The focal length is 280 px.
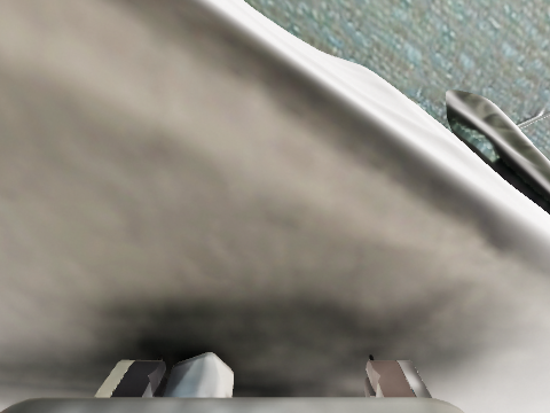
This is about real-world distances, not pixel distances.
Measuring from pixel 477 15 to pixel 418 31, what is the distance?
10.8cm

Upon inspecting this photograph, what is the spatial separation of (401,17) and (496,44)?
0.20m

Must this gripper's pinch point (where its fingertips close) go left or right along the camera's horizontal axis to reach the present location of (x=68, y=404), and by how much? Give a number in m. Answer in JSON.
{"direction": "left", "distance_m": 0.032}

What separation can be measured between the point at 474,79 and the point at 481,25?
9.7cm

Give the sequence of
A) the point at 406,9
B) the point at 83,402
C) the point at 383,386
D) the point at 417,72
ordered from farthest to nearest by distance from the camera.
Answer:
the point at 417,72 > the point at 406,9 > the point at 383,386 > the point at 83,402

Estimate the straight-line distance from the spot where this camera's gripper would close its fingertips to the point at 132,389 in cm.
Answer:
4.3

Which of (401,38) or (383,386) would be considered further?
(401,38)

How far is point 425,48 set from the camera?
54.2 centimetres

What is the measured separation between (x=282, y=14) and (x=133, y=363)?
588 millimetres

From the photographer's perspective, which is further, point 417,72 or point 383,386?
point 417,72

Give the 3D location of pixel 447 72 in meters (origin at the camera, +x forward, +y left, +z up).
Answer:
(0.564, -0.358, 0.276)

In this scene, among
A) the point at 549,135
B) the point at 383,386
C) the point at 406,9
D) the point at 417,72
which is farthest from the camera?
the point at 549,135

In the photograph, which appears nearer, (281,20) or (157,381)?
(157,381)

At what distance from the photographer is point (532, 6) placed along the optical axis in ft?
1.66

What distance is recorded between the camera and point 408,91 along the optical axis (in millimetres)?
582

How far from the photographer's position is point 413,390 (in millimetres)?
83

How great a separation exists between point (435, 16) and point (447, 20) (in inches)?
0.95

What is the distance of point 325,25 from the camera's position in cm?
52.3

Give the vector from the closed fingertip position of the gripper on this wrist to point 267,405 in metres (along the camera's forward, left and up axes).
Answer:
(-0.054, -0.002, 0.027)

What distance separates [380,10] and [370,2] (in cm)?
2.4

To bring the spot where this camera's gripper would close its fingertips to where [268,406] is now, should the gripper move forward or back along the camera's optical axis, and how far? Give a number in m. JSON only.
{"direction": "back", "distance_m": 0.054}

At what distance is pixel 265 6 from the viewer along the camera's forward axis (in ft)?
1.67

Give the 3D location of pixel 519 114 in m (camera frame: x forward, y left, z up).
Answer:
(0.606, -0.550, 0.207)

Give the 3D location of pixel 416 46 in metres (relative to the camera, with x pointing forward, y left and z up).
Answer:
(0.540, -0.281, 0.315)

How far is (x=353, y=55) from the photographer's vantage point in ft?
1.80

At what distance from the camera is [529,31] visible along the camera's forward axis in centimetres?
52.7

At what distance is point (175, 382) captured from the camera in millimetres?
98
